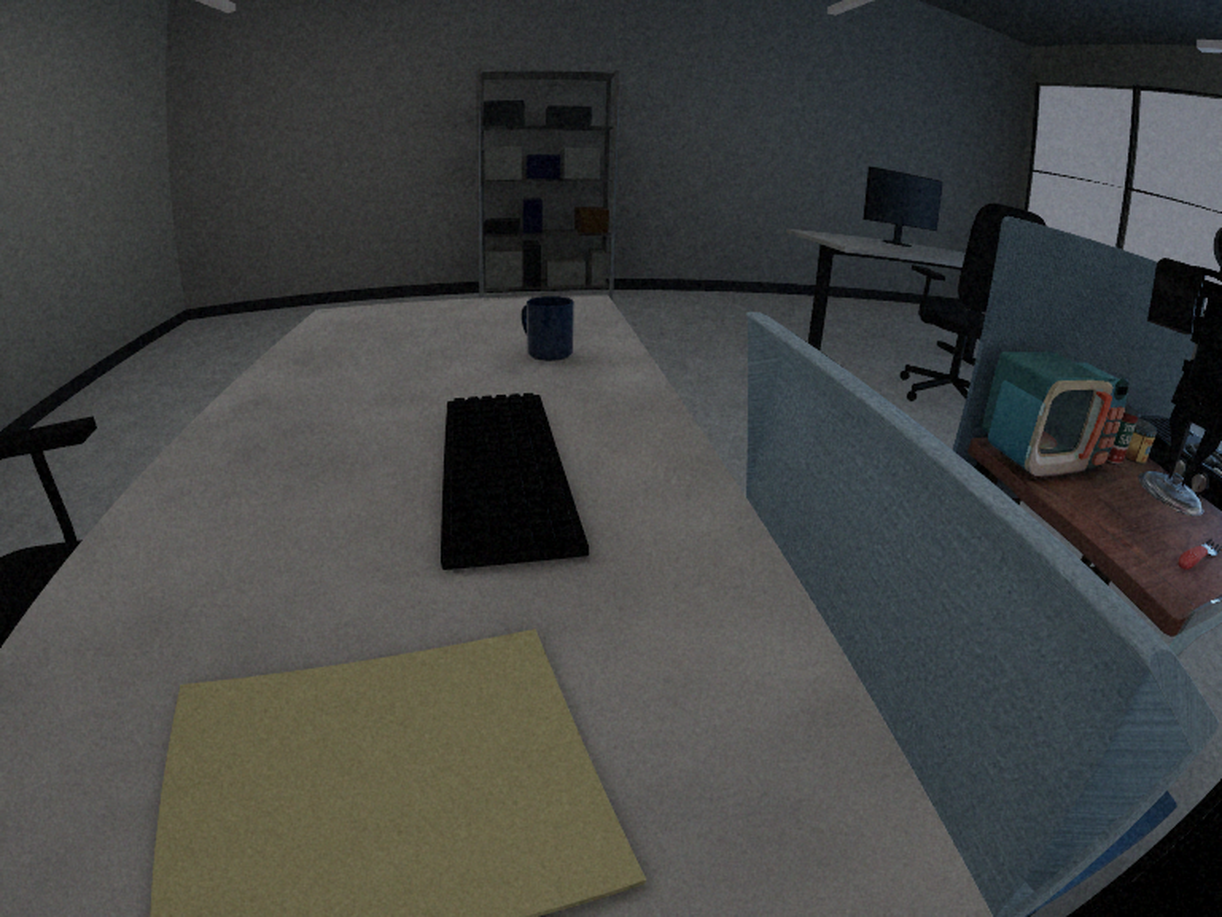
Q1. Do you know how wide the desk mug is in m? Return JSON.
A1. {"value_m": 0.083}

Q2. I'd like the distance from the camera to the keyboard. I need it in m. Return JSON.
A2. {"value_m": 0.584}

Q3. Now determine: the desk mug or the silver pot lid at (1151, 483), which is farther from the camera? Return JSON.
A3. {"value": "desk mug"}

